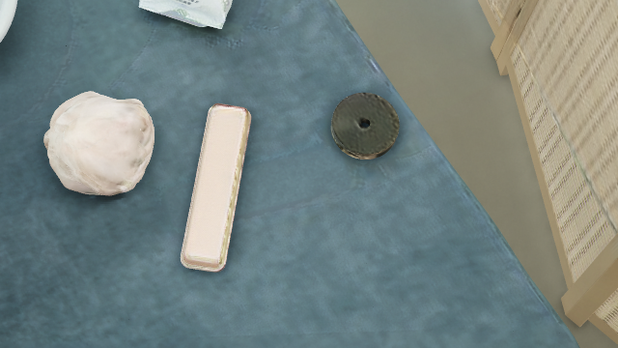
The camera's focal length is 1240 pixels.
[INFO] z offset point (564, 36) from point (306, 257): 0.6 m
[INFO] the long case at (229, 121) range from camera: 1.5 m
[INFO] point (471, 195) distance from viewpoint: 1.5 m
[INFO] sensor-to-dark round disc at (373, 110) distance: 1.5 m
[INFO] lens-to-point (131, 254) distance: 1.4 m
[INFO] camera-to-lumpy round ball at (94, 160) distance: 1.4 m
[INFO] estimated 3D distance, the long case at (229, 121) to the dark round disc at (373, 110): 0.2 m
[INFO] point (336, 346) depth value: 1.4 m
